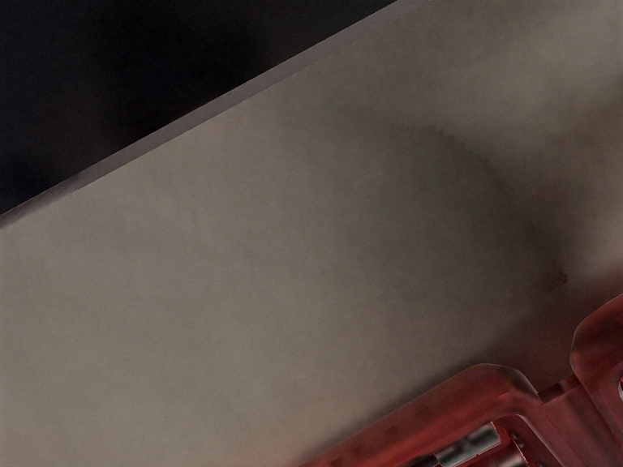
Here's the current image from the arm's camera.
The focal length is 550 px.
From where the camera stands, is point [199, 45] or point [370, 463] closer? point [370, 463]
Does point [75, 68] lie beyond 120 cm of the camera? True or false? false
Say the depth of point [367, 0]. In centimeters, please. roughly 81.4 cm
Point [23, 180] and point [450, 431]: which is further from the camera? point [23, 180]
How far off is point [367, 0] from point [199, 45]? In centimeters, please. roughly 25.7 cm
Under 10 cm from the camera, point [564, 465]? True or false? false
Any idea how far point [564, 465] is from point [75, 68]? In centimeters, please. roughly 81.7 cm
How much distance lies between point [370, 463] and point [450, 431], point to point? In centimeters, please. roughly 2.4 cm
